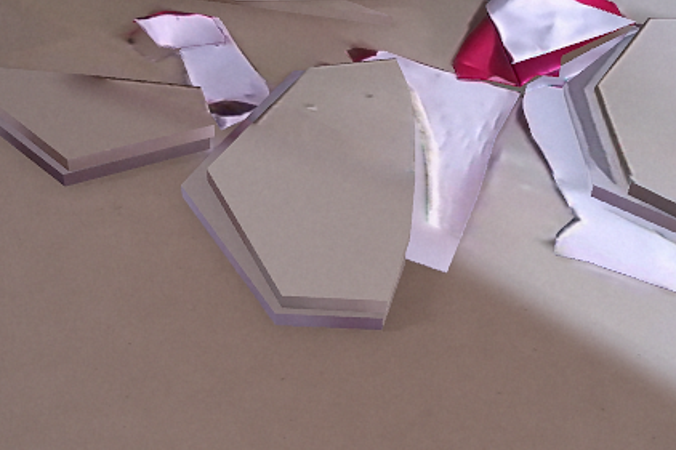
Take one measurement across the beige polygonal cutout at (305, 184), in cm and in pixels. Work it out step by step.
Actual size ≈ 21.2 cm
Edge pixels: (209, 184), (414, 184)
Size in the image = 414 - 209 = 205 px
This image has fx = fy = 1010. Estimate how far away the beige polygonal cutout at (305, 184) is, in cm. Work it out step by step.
Depth = focal length × actual size / size in the image = 1010 × 21.2 / 205 = 104.4 cm
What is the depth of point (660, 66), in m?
1.27
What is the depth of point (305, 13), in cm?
135.8
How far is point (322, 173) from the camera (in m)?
1.06
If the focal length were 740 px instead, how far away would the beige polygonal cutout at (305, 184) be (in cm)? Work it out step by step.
Depth = focal length × actual size / size in the image = 740 × 21.2 / 205 = 76.5 cm
